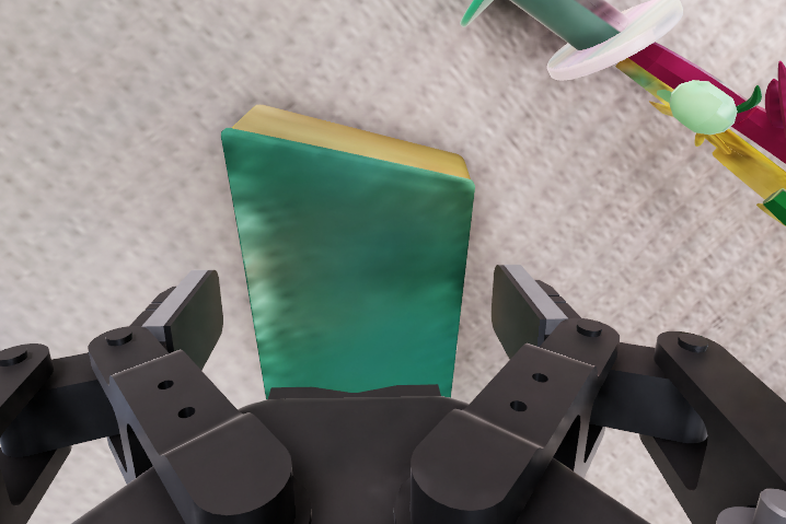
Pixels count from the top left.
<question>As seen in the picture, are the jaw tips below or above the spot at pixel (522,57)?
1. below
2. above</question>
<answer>1.</answer>
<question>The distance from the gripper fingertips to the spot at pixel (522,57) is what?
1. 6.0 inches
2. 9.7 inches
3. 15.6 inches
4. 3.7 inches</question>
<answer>4.</answer>
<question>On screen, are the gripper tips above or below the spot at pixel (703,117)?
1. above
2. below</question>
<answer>2.</answer>
